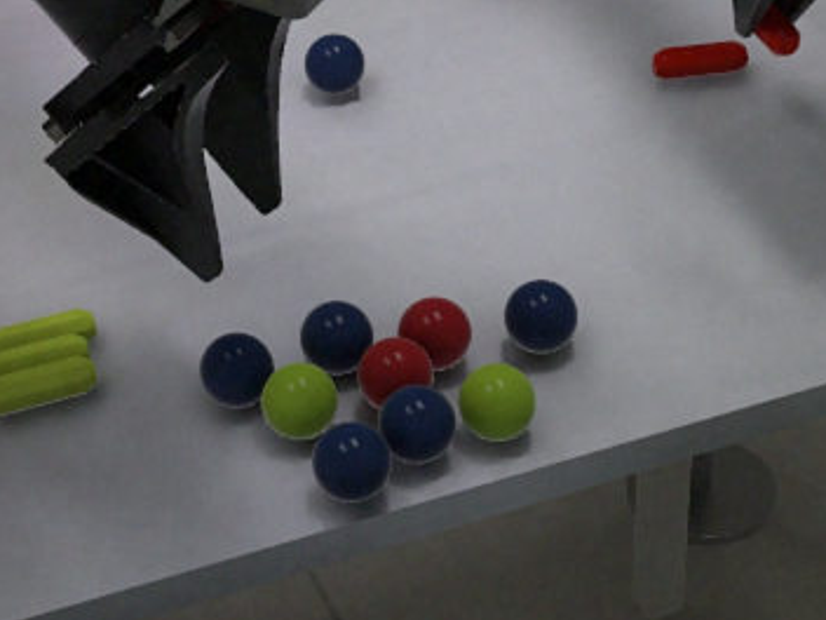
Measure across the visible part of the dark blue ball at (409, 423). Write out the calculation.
Physical size ≈ 3.3 cm
Edge pixels: (377, 423), (455, 423)
Size in pixels = 455 - 377 = 78 px
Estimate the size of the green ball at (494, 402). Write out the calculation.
Physical size ≈ 3.4 cm
Edge pixels: (457, 402), (536, 402)
Size in pixels = 536 - 457 = 79 px
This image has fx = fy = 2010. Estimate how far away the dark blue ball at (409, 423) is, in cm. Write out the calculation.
Distance = focal length * physical size / size in pixels = 2010 * 3.3 / 78 = 85.0 cm
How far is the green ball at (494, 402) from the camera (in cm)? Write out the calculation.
Distance = focal length * physical size / size in pixels = 2010 * 3.4 / 79 = 86.5 cm
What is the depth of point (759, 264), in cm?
97.3
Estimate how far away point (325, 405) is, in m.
0.871
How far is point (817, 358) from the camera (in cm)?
91.2
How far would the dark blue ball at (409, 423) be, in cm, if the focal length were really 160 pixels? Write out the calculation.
Distance = focal length * physical size / size in pixels = 160 * 3.3 / 78 = 6.8 cm
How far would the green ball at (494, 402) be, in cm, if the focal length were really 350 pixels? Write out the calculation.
Distance = focal length * physical size / size in pixels = 350 * 3.4 / 79 = 15.1 cm
